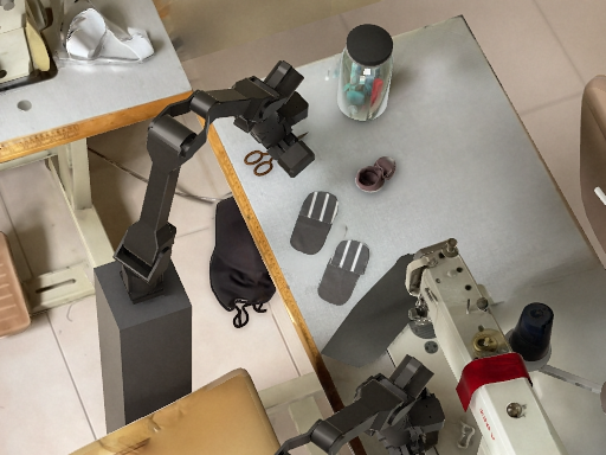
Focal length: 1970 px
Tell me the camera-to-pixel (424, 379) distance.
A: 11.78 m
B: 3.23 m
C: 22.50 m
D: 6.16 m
B
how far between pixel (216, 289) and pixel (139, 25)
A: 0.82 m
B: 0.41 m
A
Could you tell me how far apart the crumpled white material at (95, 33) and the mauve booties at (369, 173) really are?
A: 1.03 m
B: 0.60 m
B
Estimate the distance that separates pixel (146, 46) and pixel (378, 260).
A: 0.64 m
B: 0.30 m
A
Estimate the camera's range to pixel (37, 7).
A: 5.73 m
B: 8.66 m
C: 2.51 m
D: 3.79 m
D
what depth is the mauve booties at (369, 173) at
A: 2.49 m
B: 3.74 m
B
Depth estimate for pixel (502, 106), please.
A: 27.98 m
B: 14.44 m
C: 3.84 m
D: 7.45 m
C
